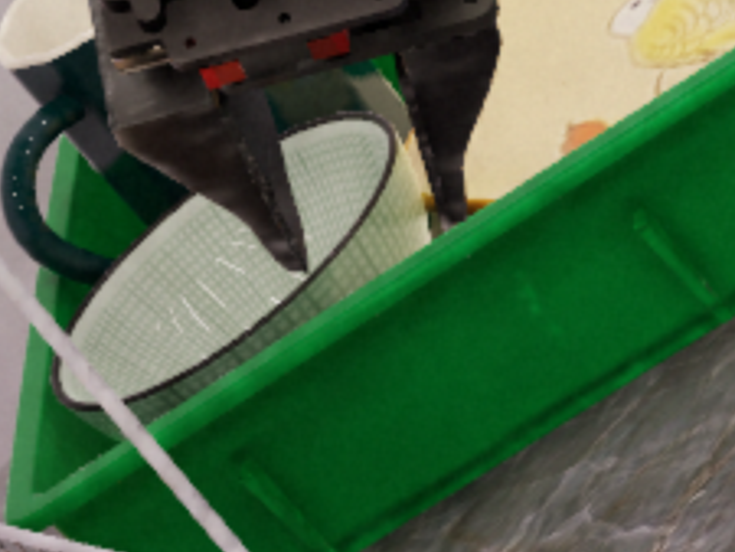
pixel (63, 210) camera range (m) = 1.62
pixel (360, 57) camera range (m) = 1.17
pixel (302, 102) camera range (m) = 1.58
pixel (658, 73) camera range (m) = 1.52
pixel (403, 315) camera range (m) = 1.44
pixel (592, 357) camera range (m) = 1.45
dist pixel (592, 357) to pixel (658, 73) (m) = 0.10
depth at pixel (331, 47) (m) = 1.17
